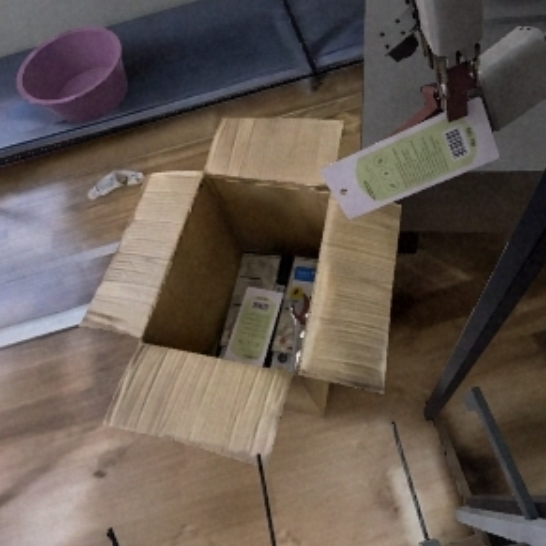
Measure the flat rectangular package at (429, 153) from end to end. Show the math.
Real size ≈ 18.3 cm
Edge pixels: (336, 196), (489, 126)
Size in the image = √((489 − 336)² + (196 − 126)²) = 168 px
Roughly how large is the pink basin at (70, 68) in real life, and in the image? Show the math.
Real size ≈ 29.9 cm
Edge pixels: (17, 85), (123, 67)
Size in the image = √((123 − 17)² + (85 − 67)²) = 108 px
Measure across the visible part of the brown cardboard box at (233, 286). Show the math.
Real size ≈ 45.9 cm
Edge pixels: (105, 275), (390, 301)
Size in the image = √((390 − 105)² + (301 − 275)²) = 286 px
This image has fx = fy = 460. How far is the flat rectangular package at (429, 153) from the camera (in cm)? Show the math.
Distance from the camera = focal length × real size / size in the image = 460 × 18.3 / 168 = 50.1 cm
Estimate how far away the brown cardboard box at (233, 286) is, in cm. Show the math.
Distance from the camera = focal length × real size / size in the image = 460 × 45.9 / 286 = 73.8 cm
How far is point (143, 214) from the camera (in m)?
0.811
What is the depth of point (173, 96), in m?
1.372
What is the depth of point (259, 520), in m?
0.892
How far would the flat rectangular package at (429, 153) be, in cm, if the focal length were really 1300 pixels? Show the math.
Distance from the camera = focal length × real size / size in the image = 1300 × 18.3 / 168 = 141.6 cm
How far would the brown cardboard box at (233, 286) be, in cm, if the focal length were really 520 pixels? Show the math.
Distance from the camera = focal length × real size / size in the image = 520 × 45.9 / 286 = 83.5 cm
